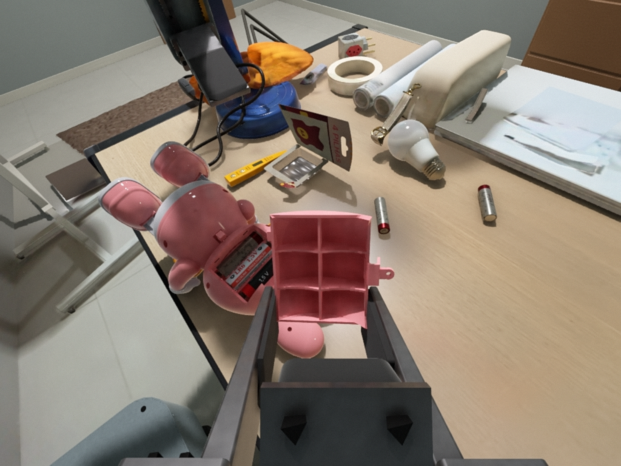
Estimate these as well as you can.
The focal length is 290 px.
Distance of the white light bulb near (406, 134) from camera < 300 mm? no
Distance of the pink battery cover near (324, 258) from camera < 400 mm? yes
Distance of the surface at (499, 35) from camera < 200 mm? no
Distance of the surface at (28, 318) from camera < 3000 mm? yes
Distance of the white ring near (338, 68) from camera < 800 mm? yes
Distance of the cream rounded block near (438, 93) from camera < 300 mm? no
